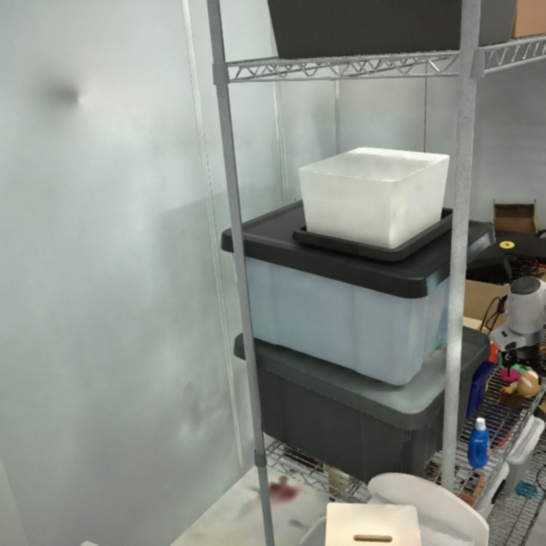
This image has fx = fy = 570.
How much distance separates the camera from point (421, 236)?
123 cm
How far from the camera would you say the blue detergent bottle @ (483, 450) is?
140 cm
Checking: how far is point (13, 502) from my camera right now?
158 cm
